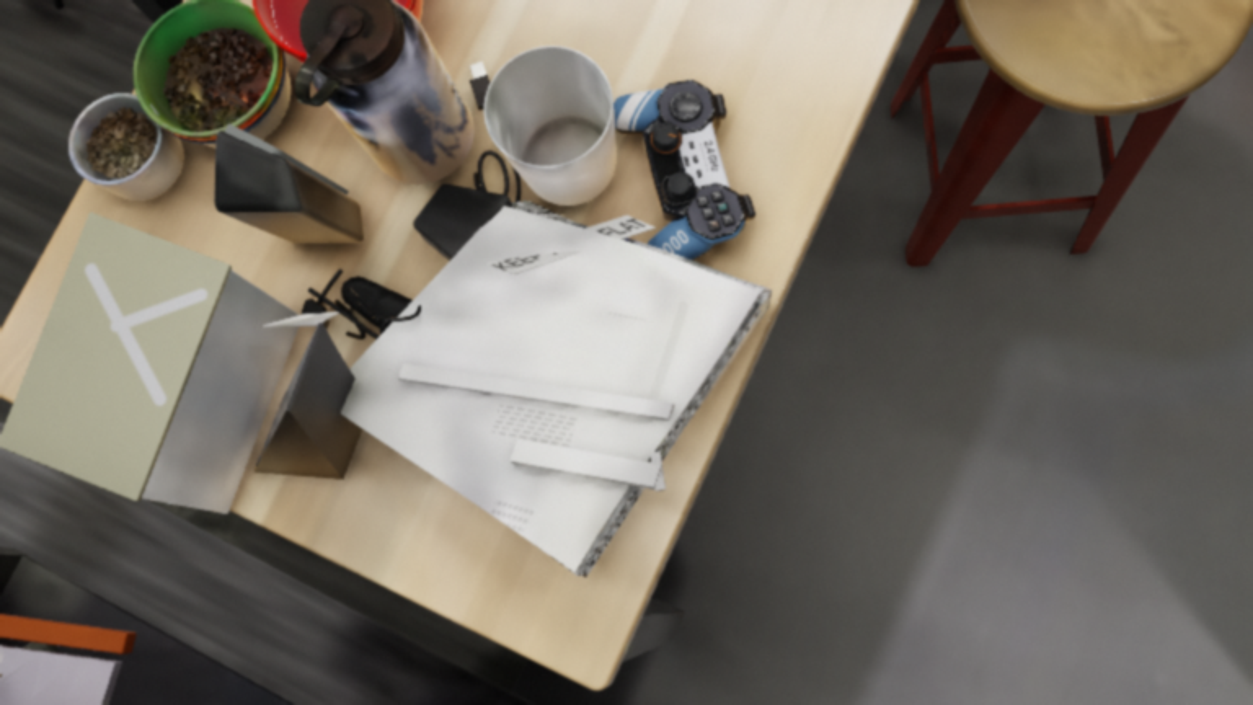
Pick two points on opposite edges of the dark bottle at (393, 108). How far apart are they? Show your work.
True span ≈ 8.9 cm
Opposite edges: (357, 139), (445, 66)
Apparent span = sqrt((445 - 357)^2 + (139 - 66)^2) = 114 px
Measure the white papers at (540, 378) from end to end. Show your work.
True span ≈ 23.5 cm
Opposite edges: (461, 495), (634, 243)
Apparent span = sqrt((634 - 461)^2 + (495 - 243)^2) = 306 px
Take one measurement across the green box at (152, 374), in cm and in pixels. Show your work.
True span ≈ 17.9 cm
Opposite edges: (107, 490), (201, 253)
Apparent span = sqrt((201 - 107)^2 + (490 - 253)^2) = 255 px
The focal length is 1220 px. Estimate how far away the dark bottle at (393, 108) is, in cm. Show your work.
Distance = focal length * true span / apparent span = 1220 * 8.9 / 114 = 95.2 cm
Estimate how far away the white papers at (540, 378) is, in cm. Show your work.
Distance = focal length * true span / apparent span = 1220 * 23.5 / 306 = 93.7 cm
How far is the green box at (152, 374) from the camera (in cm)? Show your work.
Distance = focal length * true span / apparent span = 1220 * 17.9 / 255 = 85.6 cm
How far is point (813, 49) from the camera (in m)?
1.028
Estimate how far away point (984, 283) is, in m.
2.014
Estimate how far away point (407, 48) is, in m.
0.868
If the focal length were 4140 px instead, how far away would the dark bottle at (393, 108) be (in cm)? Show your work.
Distance = focal length * true span / apparent span = 4140 * 8.9 / 114 = 323.2 cm
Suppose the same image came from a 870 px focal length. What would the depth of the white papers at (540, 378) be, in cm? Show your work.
Distance = focal length * true span / apparent span = 870 * 23.5 / 306 = 66.8 cm
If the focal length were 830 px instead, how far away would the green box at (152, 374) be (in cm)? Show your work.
Distance = focal length * true span / apparent span = 830 * 17.9 / 255 = 58.3 cm
